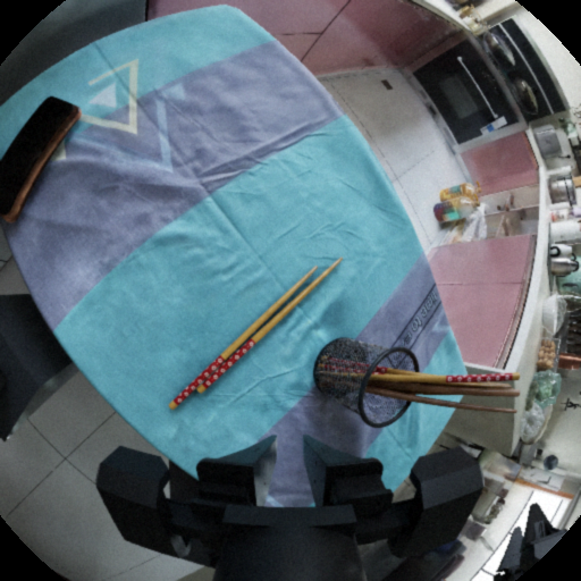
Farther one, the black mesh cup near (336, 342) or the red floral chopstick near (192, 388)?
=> black mesh cup
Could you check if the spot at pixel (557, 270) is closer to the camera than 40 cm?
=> no
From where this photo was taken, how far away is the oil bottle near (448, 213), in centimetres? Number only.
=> 145.1
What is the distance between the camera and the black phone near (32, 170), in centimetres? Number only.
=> 15.4
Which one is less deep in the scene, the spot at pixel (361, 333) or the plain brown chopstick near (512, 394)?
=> plain brown chopstick near (512, 394)
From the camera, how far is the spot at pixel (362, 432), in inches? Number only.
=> 13.5
